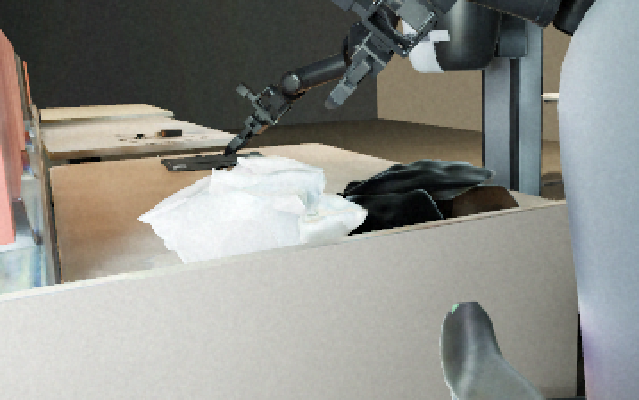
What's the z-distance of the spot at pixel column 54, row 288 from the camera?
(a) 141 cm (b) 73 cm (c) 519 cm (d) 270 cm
(b)

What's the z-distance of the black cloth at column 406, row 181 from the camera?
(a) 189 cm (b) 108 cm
(b)

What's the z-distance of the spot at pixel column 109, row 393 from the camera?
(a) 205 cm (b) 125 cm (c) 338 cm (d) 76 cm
(d)

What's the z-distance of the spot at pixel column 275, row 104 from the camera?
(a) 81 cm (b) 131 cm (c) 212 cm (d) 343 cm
(c)

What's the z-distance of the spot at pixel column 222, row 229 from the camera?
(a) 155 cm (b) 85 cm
(b)

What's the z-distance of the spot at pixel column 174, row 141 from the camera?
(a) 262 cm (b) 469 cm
(a)

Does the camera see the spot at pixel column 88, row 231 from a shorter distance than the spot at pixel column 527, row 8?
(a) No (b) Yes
(a)

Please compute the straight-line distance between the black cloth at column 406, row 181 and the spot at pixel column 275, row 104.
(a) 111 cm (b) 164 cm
(a)

